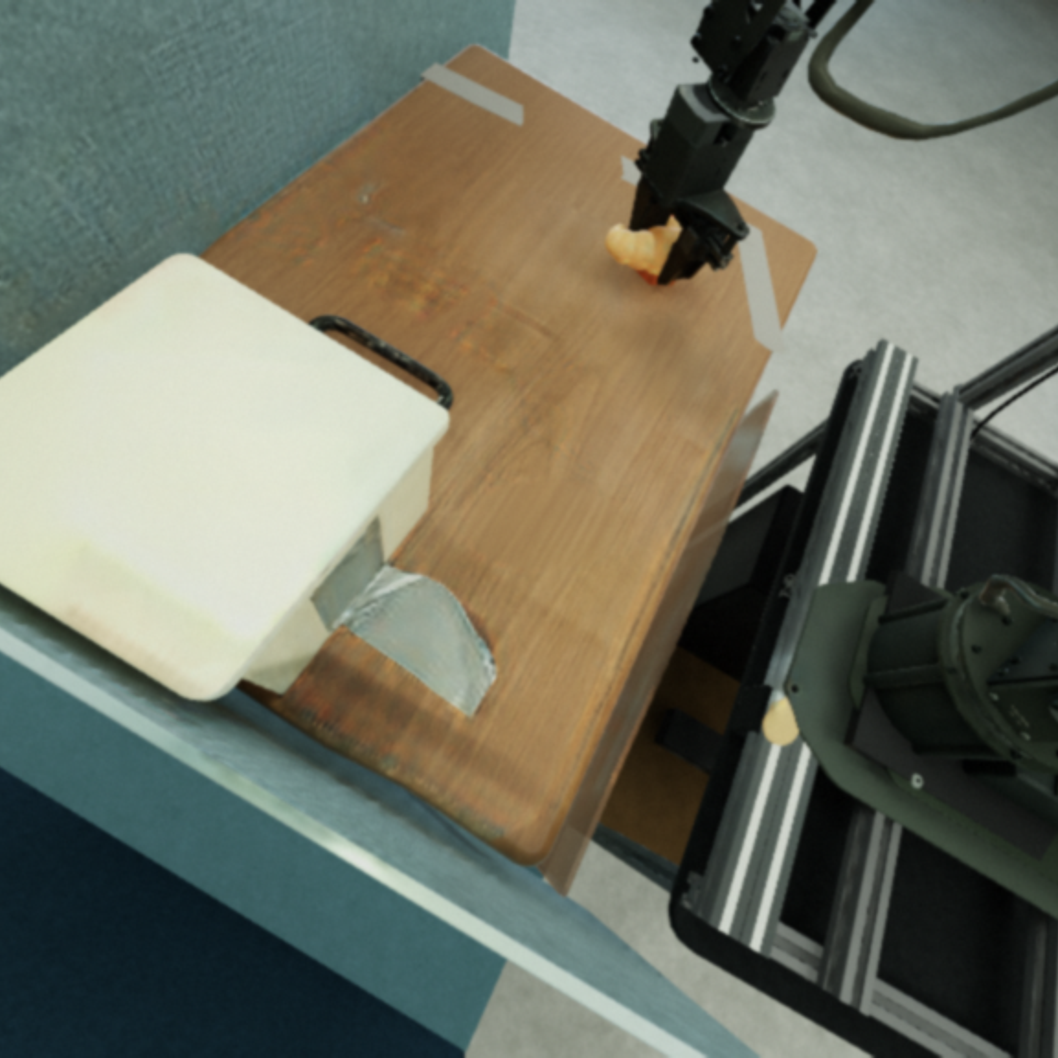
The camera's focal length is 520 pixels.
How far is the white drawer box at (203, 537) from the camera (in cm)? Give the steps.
Physical size ≈ 15.9 cm
Edges: (126, 662), (328, 336)
Size in pixels = √((328 − 126)² + (662 − 336)²) = 384 px
Depth = focal length × physical size ÷ size in pixels = 520 × 15.9 ÷ 384 = 21.5 cm
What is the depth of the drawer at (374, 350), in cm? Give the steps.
Physical size ≈ 9.6 cm
Edges: (319, 316), (453, 399)
Size in pixels = √((453 − 319)² + (399 − 316)²) = 158 px
Depth = focal length × physical size ÷ size in pixels = 520 × 9.6 ÷ 158 = 31.6 cm
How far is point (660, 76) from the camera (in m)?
1.77
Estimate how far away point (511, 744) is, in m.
0.30
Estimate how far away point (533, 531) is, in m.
0.35
